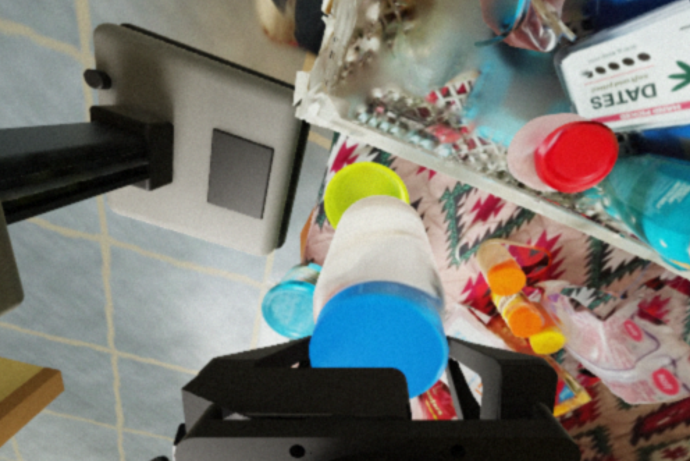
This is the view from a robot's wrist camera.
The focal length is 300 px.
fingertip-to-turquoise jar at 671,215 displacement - right by 303 millimetres, up by 66 millimetres, forward by 144 millimetres
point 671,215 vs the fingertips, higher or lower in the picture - higher
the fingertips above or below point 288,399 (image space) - above
